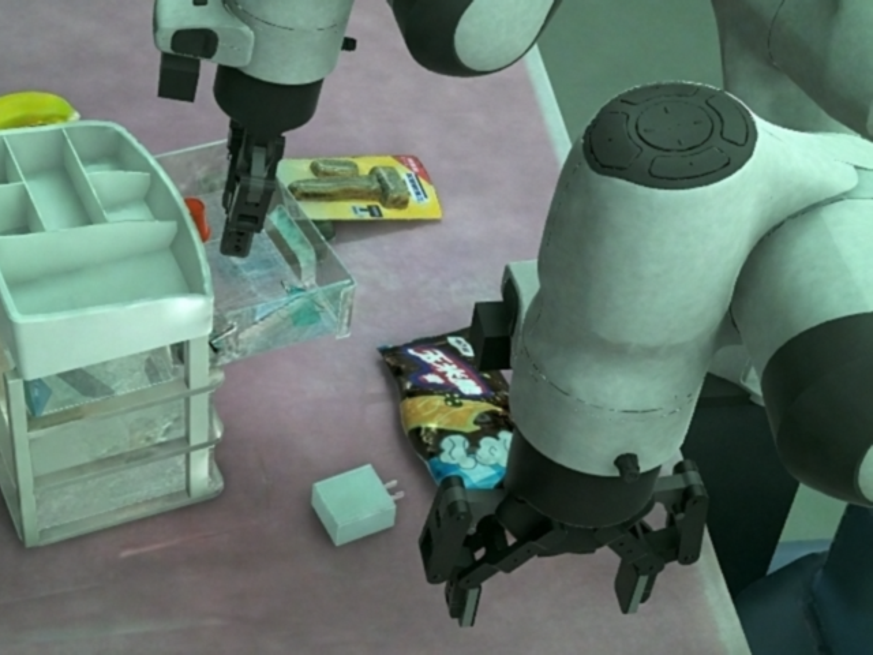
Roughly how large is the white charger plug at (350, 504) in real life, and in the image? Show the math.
Actual size: about 5.7 cm
Edges: (319, 516), (387, 492)
Apparent size = sqrt((387 - 319)^2 + (516 - 492)^2) = 72 px
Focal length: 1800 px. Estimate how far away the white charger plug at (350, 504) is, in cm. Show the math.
Depth = focal length * actual size / apparent size = 1800 * 5.7 / 72 = 142.5 cm
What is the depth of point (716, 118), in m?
0.754
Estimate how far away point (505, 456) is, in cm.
143.3
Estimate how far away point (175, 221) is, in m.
1.331
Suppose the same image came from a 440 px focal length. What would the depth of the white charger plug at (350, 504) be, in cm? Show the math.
Depth = focal length * actual size / apparent size = 440 * 5.7 / 72 = 34.8 cm
